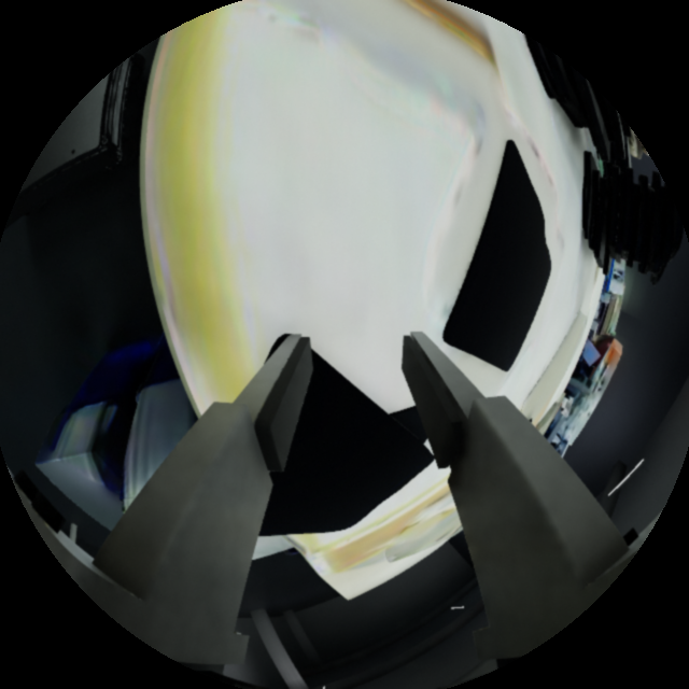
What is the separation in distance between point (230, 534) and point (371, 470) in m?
0.127

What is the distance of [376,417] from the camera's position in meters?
0.116

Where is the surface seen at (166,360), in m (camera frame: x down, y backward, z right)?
(0.039, -0.503, -0.442)

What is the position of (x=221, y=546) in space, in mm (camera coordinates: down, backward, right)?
(26, -21, -16)

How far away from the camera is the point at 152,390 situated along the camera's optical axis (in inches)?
14.82

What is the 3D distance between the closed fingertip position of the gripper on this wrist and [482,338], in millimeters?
104

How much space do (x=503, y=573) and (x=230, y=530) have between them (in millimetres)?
37

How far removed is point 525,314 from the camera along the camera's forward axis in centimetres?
16.7

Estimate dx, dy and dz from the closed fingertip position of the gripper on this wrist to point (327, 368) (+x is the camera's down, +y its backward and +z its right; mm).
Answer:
(6, -10, -10)

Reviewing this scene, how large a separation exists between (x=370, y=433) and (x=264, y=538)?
1.210 ft

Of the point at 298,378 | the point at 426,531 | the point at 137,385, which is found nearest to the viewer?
the point at 298,378

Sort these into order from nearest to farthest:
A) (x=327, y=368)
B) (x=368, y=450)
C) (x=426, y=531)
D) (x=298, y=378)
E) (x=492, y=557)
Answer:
(x=492, y=557)
(x=298, y=378)
(x=327, y=368)
(x=368, y=450)
(x=426, y=531)

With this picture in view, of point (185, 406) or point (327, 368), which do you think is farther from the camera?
point (185, 406)

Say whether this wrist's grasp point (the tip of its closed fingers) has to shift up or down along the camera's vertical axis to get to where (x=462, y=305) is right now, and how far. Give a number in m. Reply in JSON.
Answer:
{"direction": "up", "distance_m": 0.023}

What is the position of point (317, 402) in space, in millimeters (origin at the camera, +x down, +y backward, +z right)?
(23, -95, -11)

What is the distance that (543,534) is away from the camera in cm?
1.4

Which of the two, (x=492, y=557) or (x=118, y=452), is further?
(x=118, y=452)

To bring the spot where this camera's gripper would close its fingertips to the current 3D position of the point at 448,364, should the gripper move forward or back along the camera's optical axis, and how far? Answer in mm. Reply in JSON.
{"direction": "back", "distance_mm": 26}

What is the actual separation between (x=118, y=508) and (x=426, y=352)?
2.143 ft

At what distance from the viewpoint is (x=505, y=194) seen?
98 mm

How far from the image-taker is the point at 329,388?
3.77 inches

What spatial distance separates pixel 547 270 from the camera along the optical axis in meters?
0.162

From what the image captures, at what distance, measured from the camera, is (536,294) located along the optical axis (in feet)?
0.543

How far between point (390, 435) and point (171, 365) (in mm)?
555

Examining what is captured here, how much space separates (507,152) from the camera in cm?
8.6

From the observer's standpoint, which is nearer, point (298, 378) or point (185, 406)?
point (298, 378)
